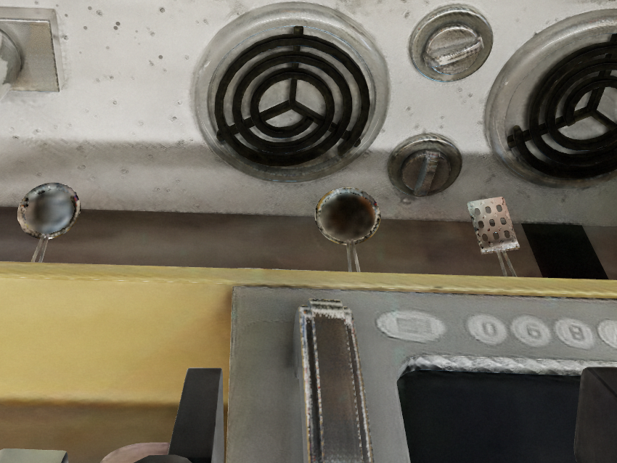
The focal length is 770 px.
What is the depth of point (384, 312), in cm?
29.5
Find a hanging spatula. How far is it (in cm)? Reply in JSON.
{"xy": [511, 243], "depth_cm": 48.5}
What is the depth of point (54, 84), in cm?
50.3
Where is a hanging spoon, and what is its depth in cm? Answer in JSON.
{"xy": [350, 224], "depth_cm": 49.4}
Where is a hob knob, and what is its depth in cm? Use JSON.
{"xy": [428, 178], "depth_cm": 54.5}
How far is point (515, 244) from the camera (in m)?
0.482
